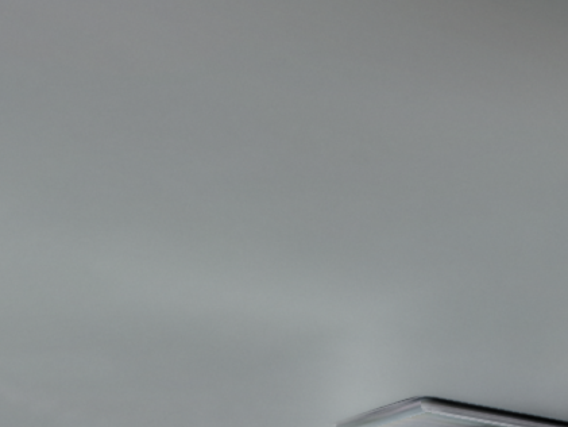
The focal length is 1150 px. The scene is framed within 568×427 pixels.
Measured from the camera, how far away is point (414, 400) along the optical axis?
1.656 feet

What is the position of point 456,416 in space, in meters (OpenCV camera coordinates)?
(0.076, 0.088, 0.505)

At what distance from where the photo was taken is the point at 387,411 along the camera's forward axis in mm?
524

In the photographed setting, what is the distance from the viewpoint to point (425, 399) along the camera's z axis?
499mm

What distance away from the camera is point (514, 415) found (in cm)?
51.6

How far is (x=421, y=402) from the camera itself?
0.50 m

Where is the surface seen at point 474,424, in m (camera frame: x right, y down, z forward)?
(0.085, 0.094, 0.518)

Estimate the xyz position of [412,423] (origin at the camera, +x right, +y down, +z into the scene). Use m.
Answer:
(0.058, 0.095, 0.524)

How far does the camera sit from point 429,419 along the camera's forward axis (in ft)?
1.68

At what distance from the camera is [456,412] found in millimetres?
503

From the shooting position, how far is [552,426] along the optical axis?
52.3cm

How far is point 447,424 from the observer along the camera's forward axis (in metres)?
0.52
